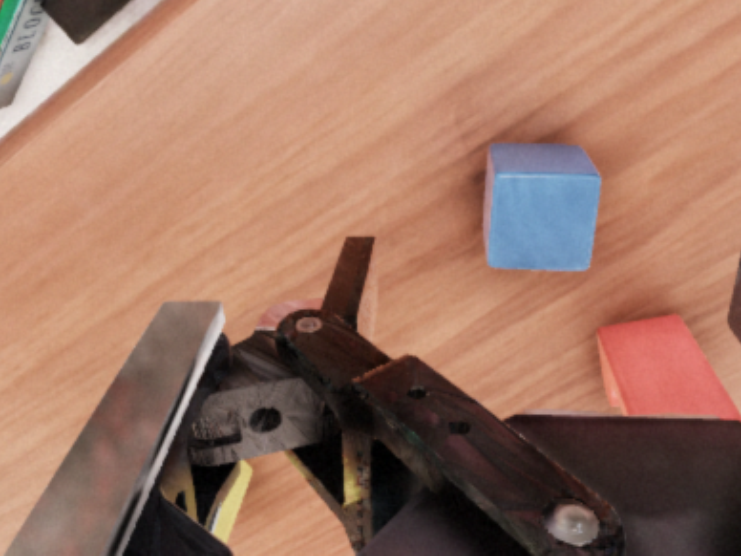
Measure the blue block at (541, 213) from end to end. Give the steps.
Physical size ~ 4.0 cm
Edge pixels: (539, 269), (544, 143)
Size in pixels = sqrt((544 - 539)**2 + (269 - 143)**2) = 126 px
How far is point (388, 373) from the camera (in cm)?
9.3
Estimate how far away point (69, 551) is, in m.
0.065
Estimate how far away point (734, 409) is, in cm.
18.3
